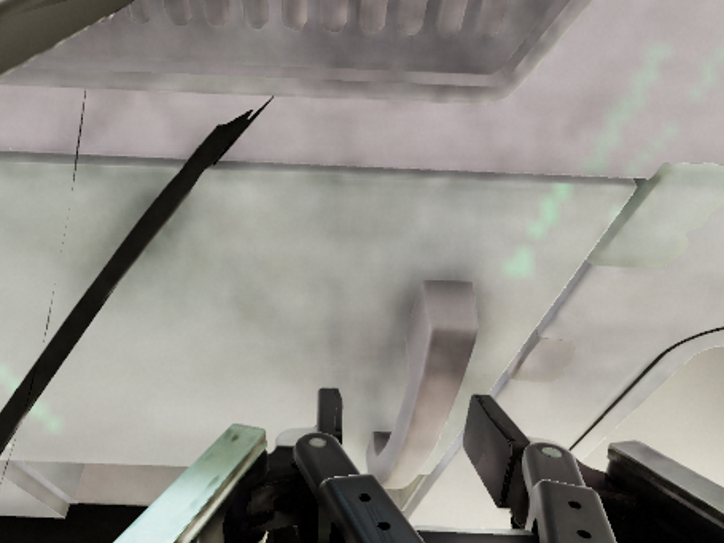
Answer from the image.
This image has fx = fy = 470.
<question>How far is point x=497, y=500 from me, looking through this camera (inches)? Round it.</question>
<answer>about 5 inches</answer>
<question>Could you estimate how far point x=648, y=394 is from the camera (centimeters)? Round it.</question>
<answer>about 18 centimeters</answer>
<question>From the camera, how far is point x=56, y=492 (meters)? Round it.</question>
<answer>about 0.28 meters</answer>
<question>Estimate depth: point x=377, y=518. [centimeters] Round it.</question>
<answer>about 8 centimeters</answer>
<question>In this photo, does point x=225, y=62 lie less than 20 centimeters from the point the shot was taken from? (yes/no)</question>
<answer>yes</answer>
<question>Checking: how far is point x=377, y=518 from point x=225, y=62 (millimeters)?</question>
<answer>about 85 millimeters</answer>
